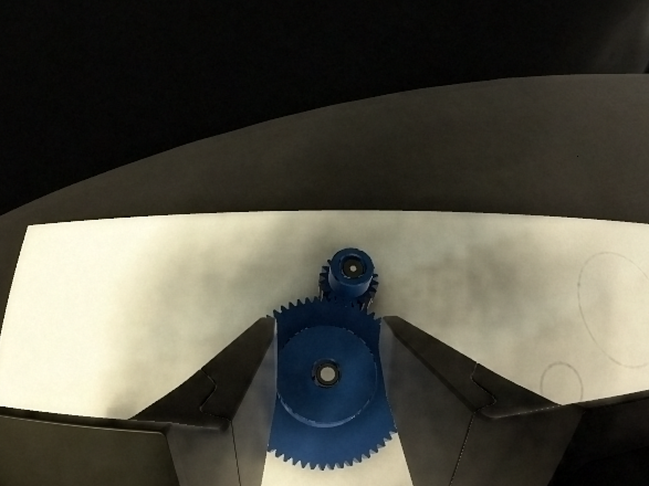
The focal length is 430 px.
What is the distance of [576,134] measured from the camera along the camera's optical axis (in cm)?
24.1

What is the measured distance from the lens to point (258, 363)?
7.7cm

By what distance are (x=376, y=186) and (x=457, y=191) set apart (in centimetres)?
4.1

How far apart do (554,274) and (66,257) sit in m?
0.224

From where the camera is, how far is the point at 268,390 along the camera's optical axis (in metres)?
0.087

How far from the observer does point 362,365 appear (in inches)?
5.20

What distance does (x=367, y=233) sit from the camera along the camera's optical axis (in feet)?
0.597

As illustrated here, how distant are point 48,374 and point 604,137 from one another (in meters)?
0.346

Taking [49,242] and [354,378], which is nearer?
[354,378]

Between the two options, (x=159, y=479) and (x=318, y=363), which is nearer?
(x=159, y=479)

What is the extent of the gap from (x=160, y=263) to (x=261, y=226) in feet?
0.150

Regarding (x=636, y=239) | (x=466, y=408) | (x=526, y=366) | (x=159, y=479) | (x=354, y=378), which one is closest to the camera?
(x=159, y=479)

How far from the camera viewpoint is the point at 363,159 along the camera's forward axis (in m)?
0.212

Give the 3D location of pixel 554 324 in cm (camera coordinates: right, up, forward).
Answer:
(10.2, -3.3, 16.6)

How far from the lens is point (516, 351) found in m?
0.159

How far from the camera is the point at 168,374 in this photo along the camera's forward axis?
145 millimetres

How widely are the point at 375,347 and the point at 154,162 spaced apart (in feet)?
0.472

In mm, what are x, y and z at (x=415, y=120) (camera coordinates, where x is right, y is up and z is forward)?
(51, 69, 230)

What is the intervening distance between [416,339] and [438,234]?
10.2cm

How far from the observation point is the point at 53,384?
13.8 centimetres

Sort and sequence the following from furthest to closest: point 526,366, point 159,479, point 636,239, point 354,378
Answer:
point 636,239 > point 526,366 > point 354,378 > point 159,479

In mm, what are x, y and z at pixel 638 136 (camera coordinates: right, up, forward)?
(234, 86, 252)
